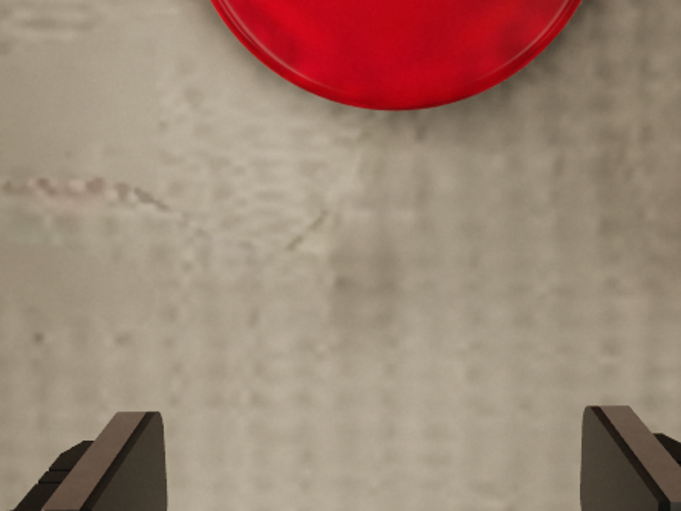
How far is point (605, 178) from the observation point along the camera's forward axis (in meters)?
0.21

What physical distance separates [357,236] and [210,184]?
0.04 metres

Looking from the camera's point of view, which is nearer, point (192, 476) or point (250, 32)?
point (250, 32)

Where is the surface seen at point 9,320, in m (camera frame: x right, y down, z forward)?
(-0.086, 0.017, 0.223)

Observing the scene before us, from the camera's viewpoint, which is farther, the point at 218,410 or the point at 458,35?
the point at 218,410

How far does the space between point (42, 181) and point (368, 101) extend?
85 millimetres

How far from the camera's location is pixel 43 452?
9.05 inches

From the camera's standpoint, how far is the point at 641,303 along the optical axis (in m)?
0.22

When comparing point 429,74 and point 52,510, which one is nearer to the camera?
point 52,510

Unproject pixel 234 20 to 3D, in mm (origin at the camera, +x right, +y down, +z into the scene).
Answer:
(-24, -54, 195)

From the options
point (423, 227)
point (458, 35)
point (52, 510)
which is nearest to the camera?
point (52, 510)

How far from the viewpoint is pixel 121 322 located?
22.2cm

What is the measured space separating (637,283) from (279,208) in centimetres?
9.4

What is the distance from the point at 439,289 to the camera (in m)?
0.22

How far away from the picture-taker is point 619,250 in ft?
0.70

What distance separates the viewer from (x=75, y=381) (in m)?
0.23

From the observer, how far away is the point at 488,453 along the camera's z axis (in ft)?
0.74

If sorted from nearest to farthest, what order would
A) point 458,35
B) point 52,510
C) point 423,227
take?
point 52,510
point 458,35
point 423,227

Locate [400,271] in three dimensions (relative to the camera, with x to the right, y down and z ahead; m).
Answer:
(0.015, 0.004, 0.217)

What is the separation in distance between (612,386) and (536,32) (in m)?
0.09

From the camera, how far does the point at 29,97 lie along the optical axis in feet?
0.69

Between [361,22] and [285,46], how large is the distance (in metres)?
0.02

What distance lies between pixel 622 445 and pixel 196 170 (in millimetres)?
128
